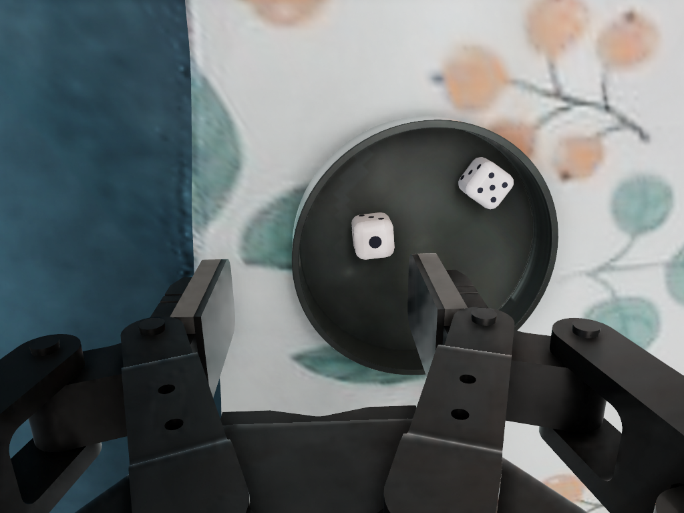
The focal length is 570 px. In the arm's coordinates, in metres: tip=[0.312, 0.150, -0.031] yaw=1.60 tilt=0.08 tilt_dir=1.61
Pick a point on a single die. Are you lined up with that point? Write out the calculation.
Single die: at (377, 244)
Spot straight below the gripper: (313, 255)
Gap right in the picture ≈ 0.019 m
Gap up in the picture ≈ 0.007 m
Picture right, in the arm's axes = (cos(yaw), sin(yaw)) = (cos(1.60), sin(1.60)) = (-0.029, 1.000)
Picture up, in the arm's axes = (-sin(yaw), cos(yaw)) = (-1.000, -0.029)
Move = gap right * picture right + gap up * picture up = 0.019 * (-0.029, 1.000) + 0.007 * (-1.000, -0.029) = (-0.008, 0.019) m
Target = tip + move = (0.312, 0.150) + (-0.008, 0.019) = (0.304, 0.169) m
Distance to move = sqrt((-0.008)^2 + 0.019^2) = 0.021 m
Lined up (within 0.02 m)? 0.021 >= 0.02, so no
